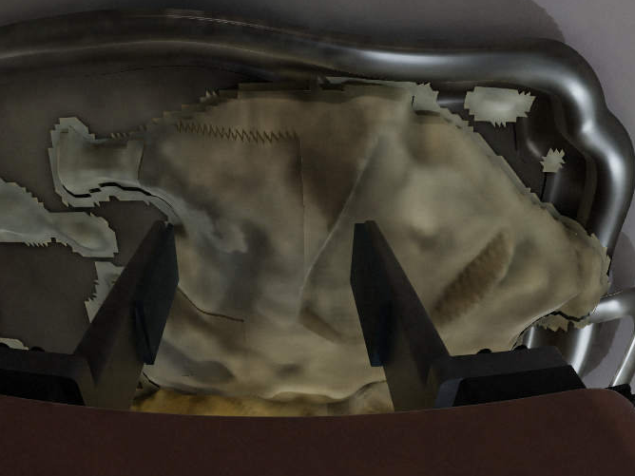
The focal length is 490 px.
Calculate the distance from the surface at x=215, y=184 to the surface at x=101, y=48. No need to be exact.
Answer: 7 cm
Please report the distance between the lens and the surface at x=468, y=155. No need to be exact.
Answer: 18 cm
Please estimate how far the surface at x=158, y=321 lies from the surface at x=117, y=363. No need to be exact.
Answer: 3 cm
